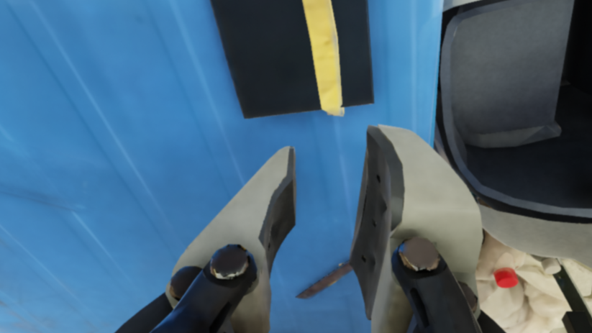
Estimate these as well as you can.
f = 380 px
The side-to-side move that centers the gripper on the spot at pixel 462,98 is 6 in to the right.
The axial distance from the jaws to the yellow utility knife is 1 in.
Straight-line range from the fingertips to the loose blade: 6 in.
